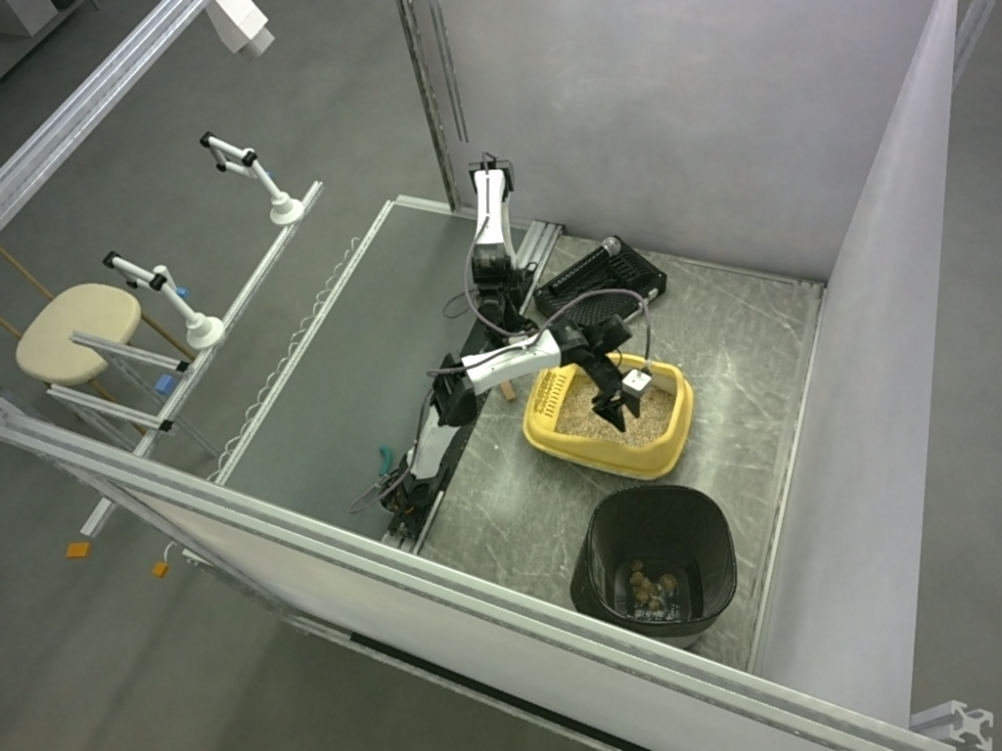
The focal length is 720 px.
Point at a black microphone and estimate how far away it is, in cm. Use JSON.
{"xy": [595, 257], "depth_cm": 187.8}
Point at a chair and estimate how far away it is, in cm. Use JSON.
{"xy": [112, 306], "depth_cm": 260.1}
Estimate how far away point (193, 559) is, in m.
1.709
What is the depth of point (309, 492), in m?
1.728
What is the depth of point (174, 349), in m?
3.047
